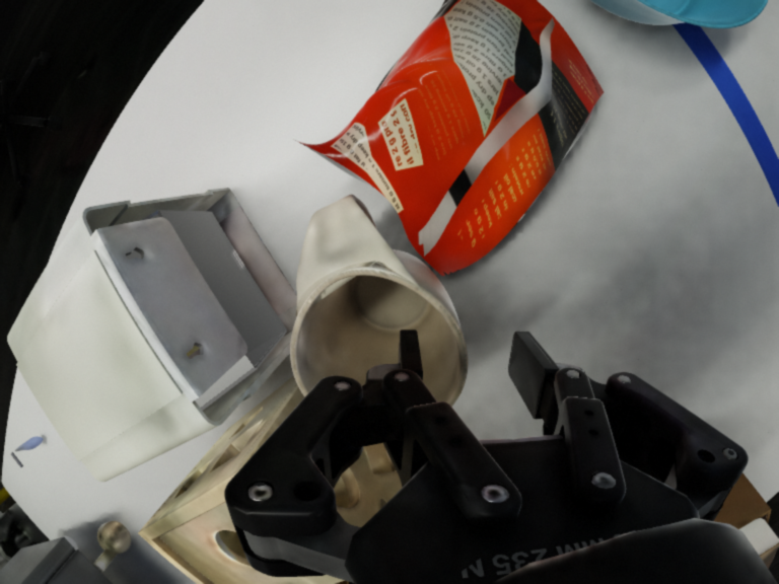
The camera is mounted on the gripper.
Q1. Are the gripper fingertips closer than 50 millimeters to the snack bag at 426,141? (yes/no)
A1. no

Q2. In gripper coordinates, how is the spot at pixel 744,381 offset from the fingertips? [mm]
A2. 279 millimeters right / 72 millimeters down / 51 millimeters forward

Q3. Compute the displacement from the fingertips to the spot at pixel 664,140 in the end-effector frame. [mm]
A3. 154 millimeters right / 112 millimeters up / 74 millimeters forward

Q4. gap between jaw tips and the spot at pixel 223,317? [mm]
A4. 116 millimeters

